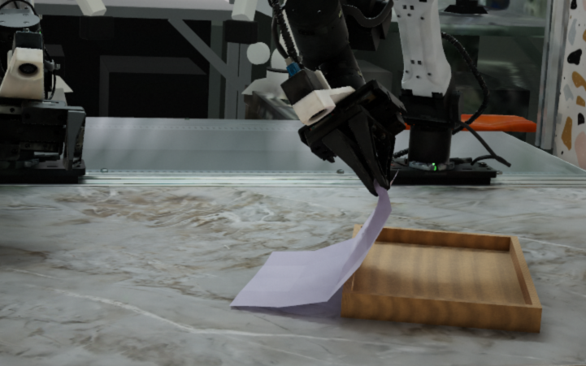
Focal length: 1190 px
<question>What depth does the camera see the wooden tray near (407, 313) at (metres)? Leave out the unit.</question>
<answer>1.14</answer>
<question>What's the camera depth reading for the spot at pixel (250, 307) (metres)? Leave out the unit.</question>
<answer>1.17</answer>
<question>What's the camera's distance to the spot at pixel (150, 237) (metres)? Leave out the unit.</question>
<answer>1.40</answer>
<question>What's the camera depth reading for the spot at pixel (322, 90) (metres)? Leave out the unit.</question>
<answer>1.18</answer>
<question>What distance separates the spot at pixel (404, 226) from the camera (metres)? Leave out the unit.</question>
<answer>1.51</answer>
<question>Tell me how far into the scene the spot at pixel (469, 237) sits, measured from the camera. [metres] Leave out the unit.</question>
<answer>1.39</answer>
